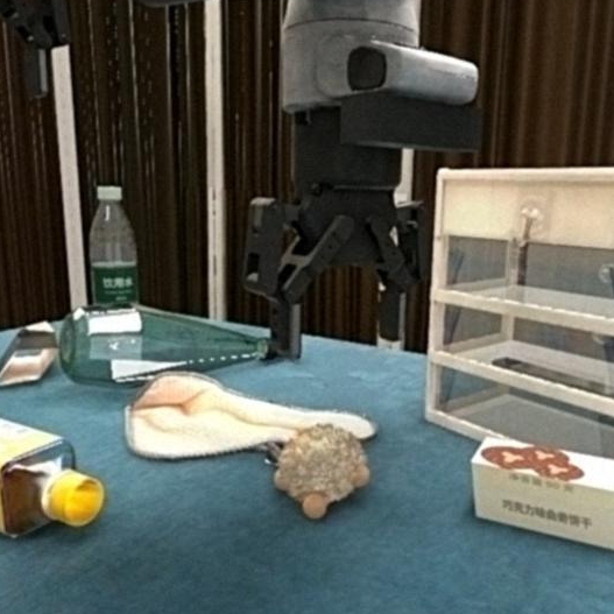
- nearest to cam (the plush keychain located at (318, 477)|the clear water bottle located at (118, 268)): plush keychain
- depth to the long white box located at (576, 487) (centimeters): 39.2
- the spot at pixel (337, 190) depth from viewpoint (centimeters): 39.9
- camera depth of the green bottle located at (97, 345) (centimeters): 65.6
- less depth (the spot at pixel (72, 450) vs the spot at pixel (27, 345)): spot at pixel (72, 450)
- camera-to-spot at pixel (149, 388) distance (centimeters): 66.3
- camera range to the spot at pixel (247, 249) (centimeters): 39.4
